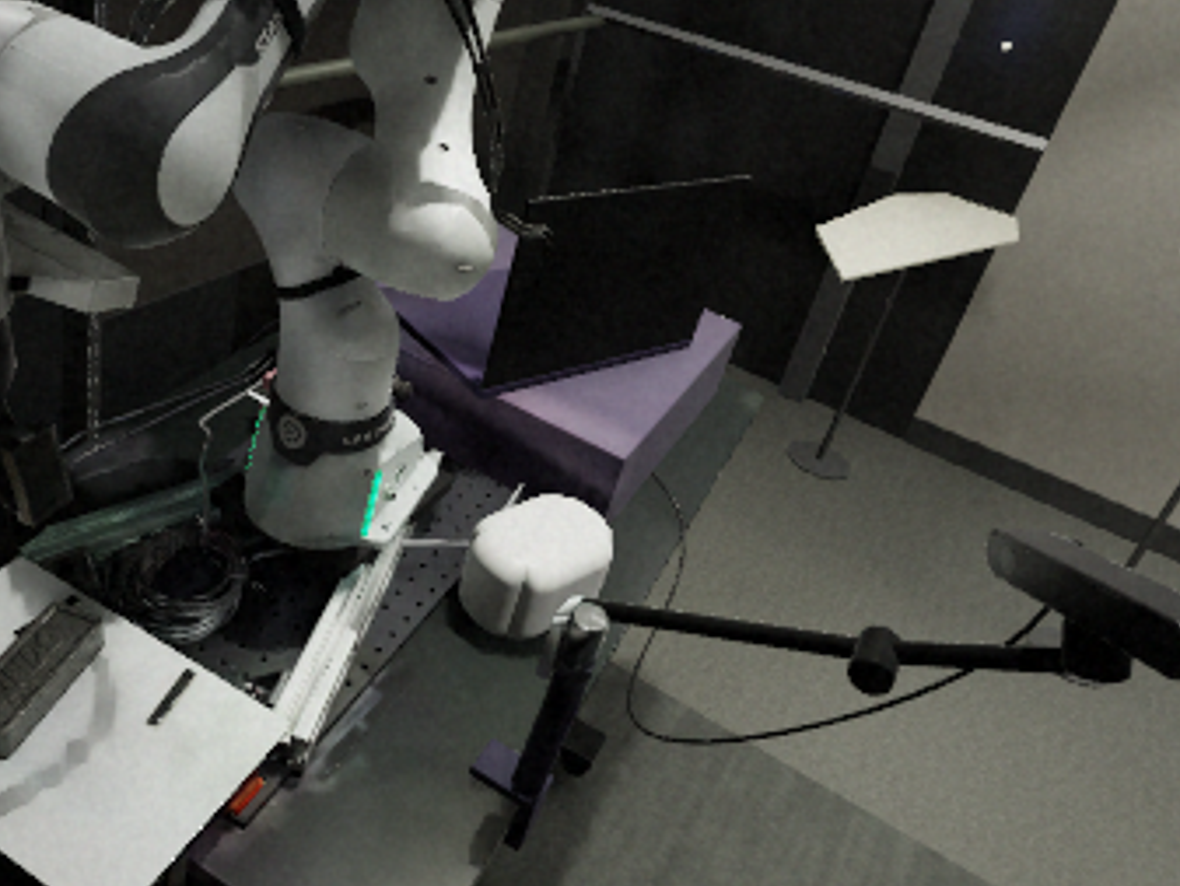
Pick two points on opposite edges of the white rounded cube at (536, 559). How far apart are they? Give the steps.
Physical span ≈ 16.4 cm
Edges: (466, 605), (601, 518)
Apparent span = √((601 - 466)² + (605 - 518)²) = 161 px
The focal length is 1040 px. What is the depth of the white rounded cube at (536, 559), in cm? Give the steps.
Depth = focal length × physical span / apparent span = 1040 × 16.4 / 161 = 105.9 cm
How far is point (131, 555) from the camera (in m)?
0.992
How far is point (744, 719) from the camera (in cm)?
203.3
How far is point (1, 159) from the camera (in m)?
0.556
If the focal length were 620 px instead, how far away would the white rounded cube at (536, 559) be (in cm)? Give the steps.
Depth = focal length × physical span / apparent span = 620 × 16.4 / 161 = 63.2 cm
